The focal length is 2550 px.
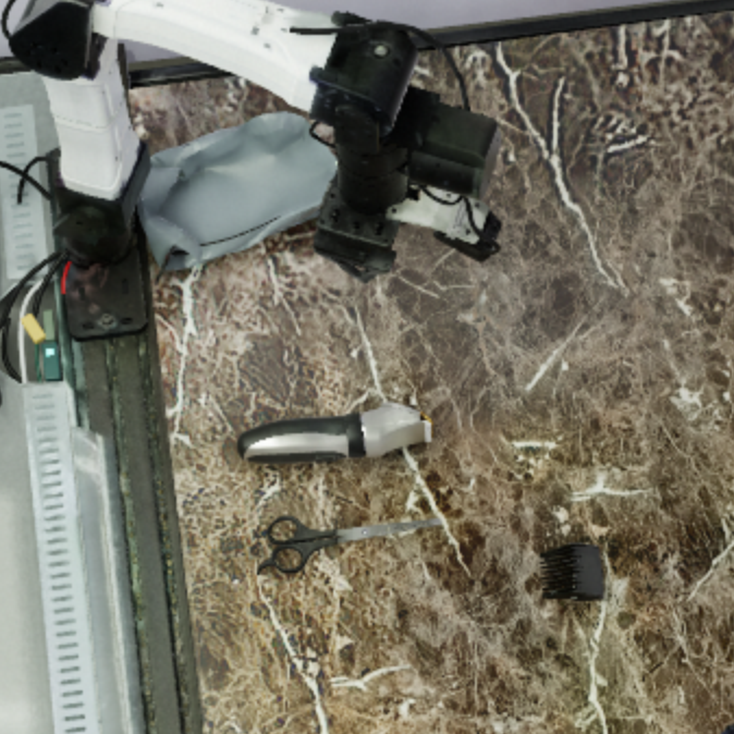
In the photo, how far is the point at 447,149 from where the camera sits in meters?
1.982

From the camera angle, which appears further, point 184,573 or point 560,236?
point 560,236

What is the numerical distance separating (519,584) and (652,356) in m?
0.252

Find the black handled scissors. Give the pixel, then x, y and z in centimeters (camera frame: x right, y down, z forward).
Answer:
(303,536), at (-5.5, 14.8, 221.8)

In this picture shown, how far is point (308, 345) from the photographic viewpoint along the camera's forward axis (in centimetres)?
231.0

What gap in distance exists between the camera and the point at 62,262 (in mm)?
2327

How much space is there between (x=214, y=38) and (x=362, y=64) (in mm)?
113

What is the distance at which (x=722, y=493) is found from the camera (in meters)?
2.239

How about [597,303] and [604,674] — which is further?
[597,303]

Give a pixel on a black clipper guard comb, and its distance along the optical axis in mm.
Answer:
(580, 573), 2192 mm

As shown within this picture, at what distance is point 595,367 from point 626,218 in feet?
0.510

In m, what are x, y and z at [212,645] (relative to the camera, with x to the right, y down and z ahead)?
(-0.132, 0.239, 2.180)

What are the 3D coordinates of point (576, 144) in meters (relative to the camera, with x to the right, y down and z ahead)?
(0.195, -0.207, 2.400)

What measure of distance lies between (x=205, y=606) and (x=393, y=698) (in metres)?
0.182

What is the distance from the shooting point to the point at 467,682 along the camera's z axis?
7.096 feet

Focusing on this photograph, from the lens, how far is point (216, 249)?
233.6cm

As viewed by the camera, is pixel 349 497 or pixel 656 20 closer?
pixel 349 497

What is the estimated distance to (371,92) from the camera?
1.930 meters

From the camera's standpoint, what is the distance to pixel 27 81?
2.436m
